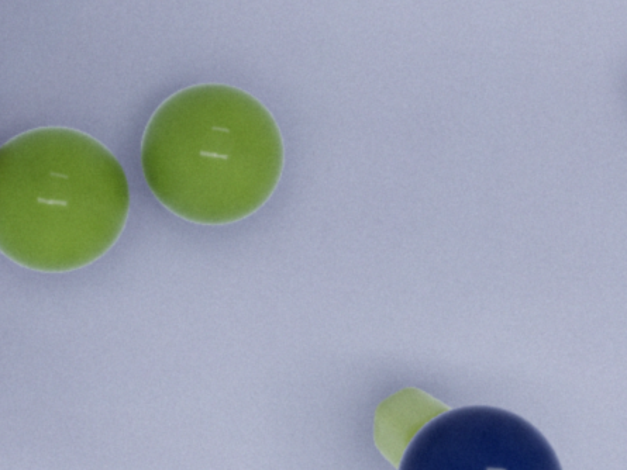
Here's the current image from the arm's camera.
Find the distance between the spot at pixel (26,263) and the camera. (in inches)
9.8 inches
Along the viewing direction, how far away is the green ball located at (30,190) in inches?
9.4 inches
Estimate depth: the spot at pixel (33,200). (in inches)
9.4 inches
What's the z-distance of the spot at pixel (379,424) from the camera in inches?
10.6 inches
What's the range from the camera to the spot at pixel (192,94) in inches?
9.8 inches
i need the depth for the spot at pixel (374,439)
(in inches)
10.9 inches
